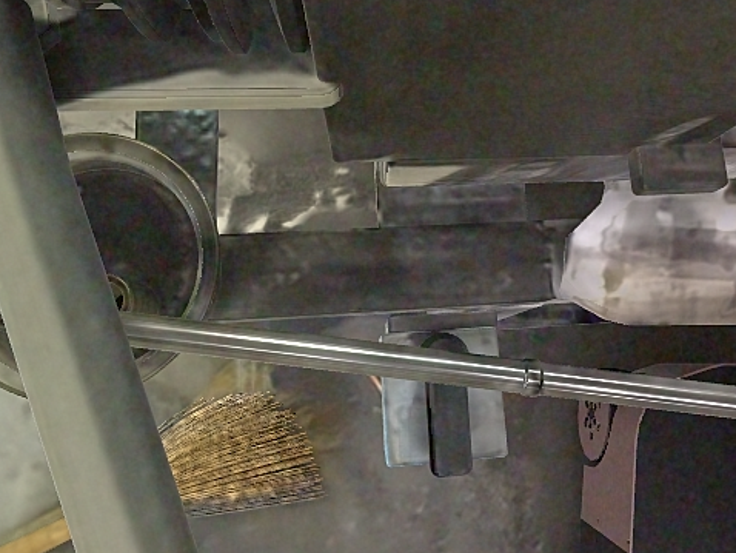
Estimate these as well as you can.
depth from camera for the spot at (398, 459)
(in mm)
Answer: 433
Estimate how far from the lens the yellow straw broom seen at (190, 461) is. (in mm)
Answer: 1036
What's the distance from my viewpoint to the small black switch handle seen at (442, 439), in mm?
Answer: 397
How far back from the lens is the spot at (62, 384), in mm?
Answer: 174
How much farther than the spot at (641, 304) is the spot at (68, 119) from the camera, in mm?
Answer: 742
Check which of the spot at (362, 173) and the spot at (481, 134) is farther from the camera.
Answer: spot at (362, 173)
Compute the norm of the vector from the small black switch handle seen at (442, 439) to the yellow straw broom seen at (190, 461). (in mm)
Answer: 733
